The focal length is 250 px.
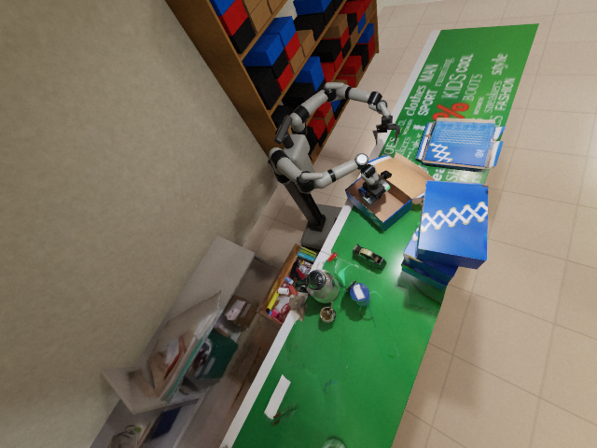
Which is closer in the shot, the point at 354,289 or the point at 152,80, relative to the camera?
the point at 354,289

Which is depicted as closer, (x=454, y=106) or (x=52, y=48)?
(x=52, y=48)

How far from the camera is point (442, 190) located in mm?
1015

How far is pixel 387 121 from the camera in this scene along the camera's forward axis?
122.5cm

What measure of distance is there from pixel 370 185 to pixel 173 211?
159.8 cm

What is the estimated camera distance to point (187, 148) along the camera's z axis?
1.961 meters

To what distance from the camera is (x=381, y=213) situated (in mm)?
1447

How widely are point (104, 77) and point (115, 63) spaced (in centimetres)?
10.8

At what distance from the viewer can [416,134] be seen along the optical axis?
1603 mm

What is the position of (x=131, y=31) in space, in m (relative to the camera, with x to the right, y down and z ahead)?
(-0.980, -1.134, 1.454)

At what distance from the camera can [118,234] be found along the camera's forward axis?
5.682 feet

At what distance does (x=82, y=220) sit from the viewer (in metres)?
1.532

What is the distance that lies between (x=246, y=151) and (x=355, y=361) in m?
2.082

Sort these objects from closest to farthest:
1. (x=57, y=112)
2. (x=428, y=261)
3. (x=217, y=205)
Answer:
(x=428, y=261) → (x=57, y=112) → (x=217, y=205)

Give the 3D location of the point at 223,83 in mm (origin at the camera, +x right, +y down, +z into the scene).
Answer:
(-607, -1135, 1996)

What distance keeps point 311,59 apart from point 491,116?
175.7 cm

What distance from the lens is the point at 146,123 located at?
166.8 centimetres
